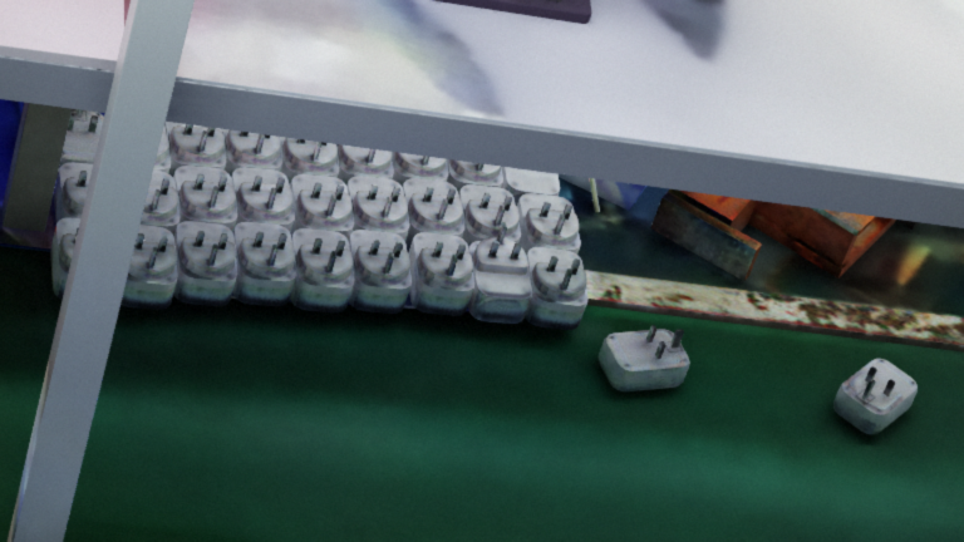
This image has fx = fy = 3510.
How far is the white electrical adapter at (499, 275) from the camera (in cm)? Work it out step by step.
Physical size ≈ 9.5 cm
Edges: (499, 322), (501, 224)
Apparent size = √((501 - 499)² + (322 - 224)²) = 98 px
Depth = focal length · physical size / apparent size = 3510 · 9.5 / 98 = 340.3 cm
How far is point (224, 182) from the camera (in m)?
3.345
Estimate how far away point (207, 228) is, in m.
3.325
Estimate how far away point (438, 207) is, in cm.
341.6
